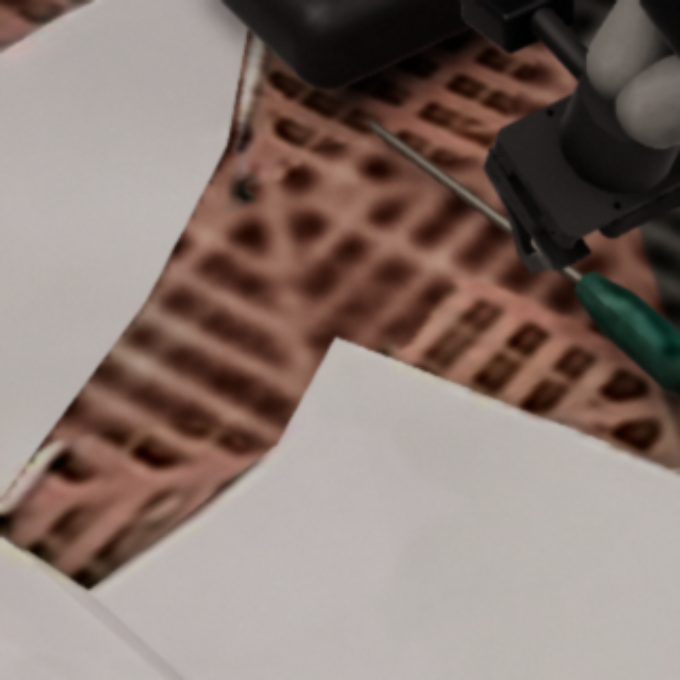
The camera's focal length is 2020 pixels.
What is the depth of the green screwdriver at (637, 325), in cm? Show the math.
True span ~ 2.9 cm
Edges: (619, 348), (653, 308)
Span in the image = sqrt((653 - 619)**2 + (348 - 308)**2) = 52 px
Distance = focal length * true span / span in the image = 2020 * 2.9 / 52 = 112.7 cm
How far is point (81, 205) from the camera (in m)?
1.211
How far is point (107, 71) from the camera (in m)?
1.292
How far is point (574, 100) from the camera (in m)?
0.930
